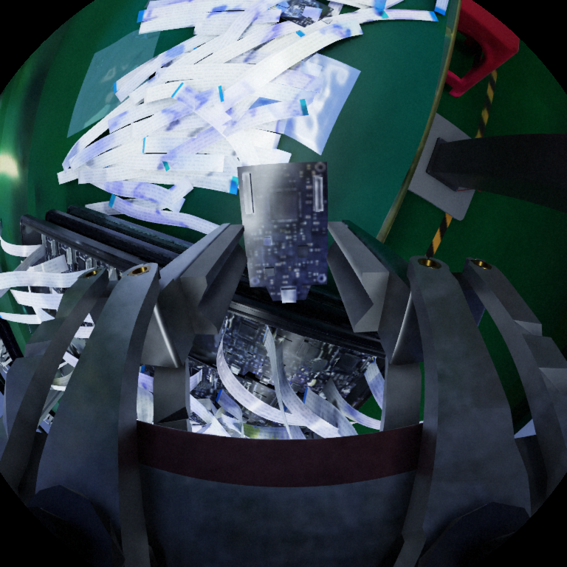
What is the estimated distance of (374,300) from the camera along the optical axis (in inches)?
2.38

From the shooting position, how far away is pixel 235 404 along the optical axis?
190 millimetres

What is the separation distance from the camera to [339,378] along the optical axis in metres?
0.19

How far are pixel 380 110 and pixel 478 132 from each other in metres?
1.23

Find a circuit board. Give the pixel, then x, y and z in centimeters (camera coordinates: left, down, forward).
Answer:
(295, 216), at (-0.6, -3.1, 10.6)

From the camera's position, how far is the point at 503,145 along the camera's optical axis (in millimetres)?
387

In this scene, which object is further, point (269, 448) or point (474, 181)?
point (474, 181)

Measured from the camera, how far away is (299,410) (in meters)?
0.13

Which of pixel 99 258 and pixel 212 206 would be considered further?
pixel 212 206

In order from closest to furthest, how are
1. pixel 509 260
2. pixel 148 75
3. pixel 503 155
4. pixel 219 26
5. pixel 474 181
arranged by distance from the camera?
pixel 219 26 < pixel 148 75 < pixel 503 155 < pixel 474 181 < pixel 509 260

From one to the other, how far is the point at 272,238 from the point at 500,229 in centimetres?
152.5

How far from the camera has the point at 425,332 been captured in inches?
1.13

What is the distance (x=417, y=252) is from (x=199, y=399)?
1.17 m

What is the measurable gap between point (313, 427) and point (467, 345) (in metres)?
0.14

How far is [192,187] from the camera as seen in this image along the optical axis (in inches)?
8.14

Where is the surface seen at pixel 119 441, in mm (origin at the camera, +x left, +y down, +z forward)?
(15, 14, 14)

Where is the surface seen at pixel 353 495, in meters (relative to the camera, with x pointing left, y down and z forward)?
(-0.006, 0.018, 0.014)

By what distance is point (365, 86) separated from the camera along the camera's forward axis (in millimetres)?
153
